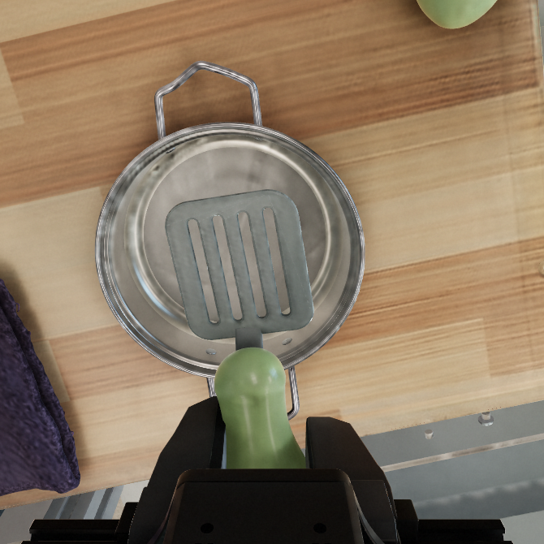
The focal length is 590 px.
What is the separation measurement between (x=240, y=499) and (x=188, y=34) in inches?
7.12

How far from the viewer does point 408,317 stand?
25.4 cm

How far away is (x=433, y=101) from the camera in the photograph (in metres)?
0.227

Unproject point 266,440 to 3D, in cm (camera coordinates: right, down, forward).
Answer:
(-0.1, 4.1, 14.6)

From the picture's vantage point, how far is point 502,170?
0.235 meters

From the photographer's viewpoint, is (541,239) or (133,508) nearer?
(133,508)

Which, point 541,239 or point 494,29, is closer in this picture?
point 494,29

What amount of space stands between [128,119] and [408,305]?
0.137 m

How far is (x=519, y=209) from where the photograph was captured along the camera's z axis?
23.9 centimetres

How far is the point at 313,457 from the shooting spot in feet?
0.451

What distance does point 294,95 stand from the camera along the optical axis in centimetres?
22.6

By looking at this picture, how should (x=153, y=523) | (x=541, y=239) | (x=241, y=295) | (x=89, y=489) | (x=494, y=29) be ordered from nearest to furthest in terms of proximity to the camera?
(x=153, y=523), (x=241, y=295), (x=494, y=29), (x=541, y=239), (x=89, y=489)

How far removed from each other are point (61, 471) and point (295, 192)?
0.517 feet

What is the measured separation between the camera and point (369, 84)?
0.737ft

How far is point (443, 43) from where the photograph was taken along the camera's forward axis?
0.220 m

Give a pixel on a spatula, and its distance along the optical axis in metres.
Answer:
[267,439], 0.146 metres

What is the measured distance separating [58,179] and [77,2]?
0.067 m

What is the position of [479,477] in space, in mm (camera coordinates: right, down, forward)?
(177, 176, 509)
